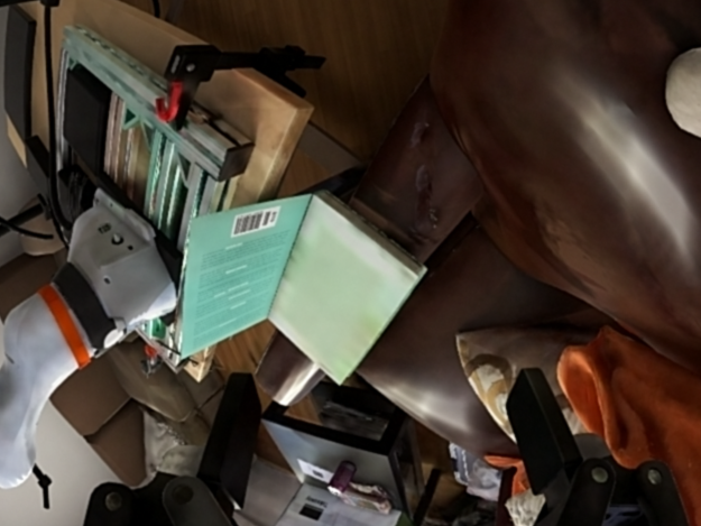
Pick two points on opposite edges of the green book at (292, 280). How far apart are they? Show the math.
Physical size ≈ 24.0 cm
Edges: (186, 263), (405, 299)
Size in pixels = sqrt((405 - 186)^2 + (299 - 263)^2) = 222 px
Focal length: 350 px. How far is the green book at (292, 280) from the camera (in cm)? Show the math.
Distance = focal length * physical size / size in pixels = 350 * 24.0 / 222 = 37.8 cm
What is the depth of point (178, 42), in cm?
29.5
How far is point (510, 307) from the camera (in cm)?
53.9
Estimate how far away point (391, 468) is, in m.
1.04
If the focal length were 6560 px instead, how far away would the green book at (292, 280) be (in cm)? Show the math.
Distance = focal length * physical size / size in pixels = 6560 * 24.0 / 222 = 709.2 cm
